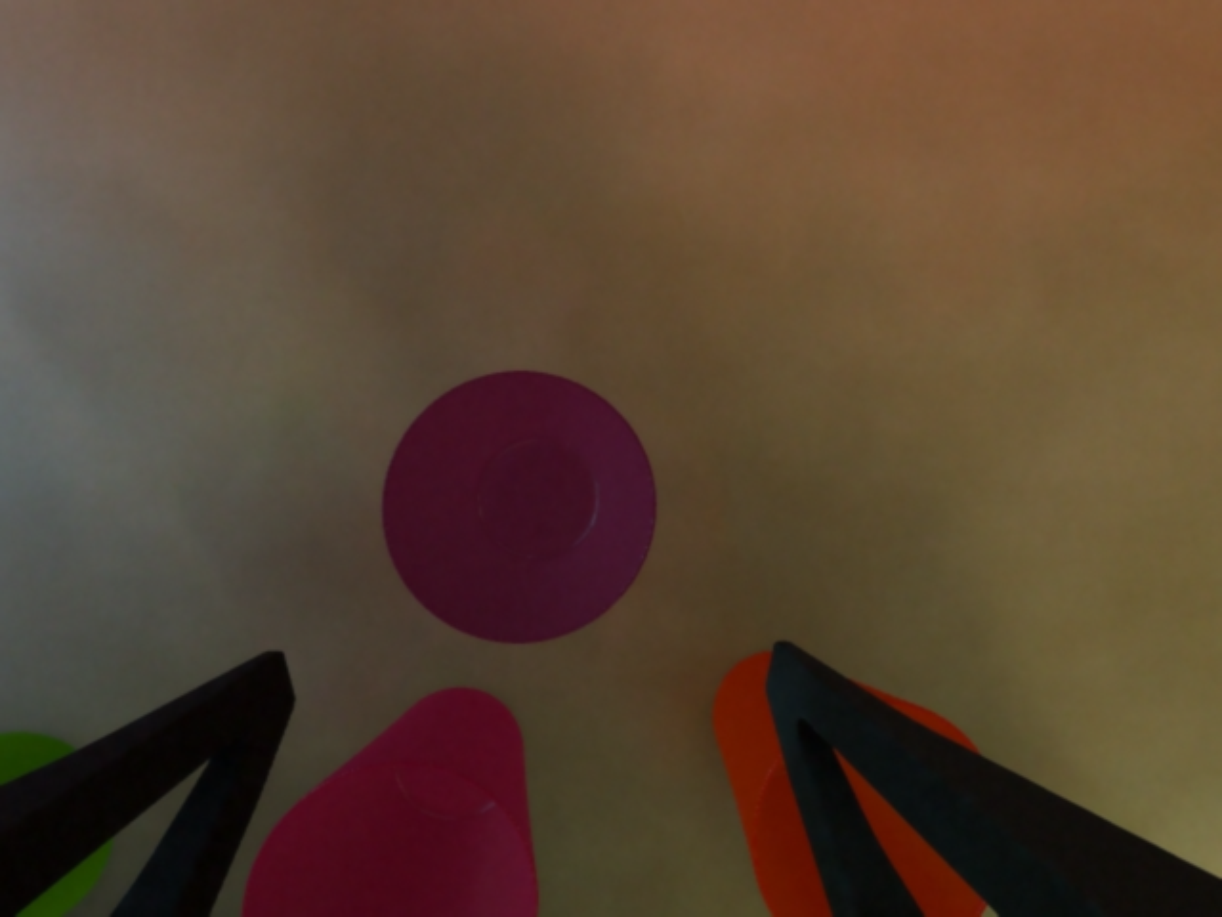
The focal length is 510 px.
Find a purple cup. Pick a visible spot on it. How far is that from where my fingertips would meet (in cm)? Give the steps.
Where the fingertips would meet: pixel (538, 671), depth ≈ 10.5 cm
Purple cup: pixel (535, 507), depth ≈ 22.7 cm
Forward = object depth - fingertip depth = 22.7 - 10.5 = 12.2 cm
Right of the fingertips ≈ -1.9 cm
Down from the fingertips ≈ -2.2 cm
Straight-line distance = √(forward² + right² + down²) = √(12.2² + (-1.9)² + (-2.2)²) = 12.5 cm
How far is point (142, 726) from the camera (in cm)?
7.1
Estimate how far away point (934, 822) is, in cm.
6.3
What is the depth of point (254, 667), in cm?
9.0
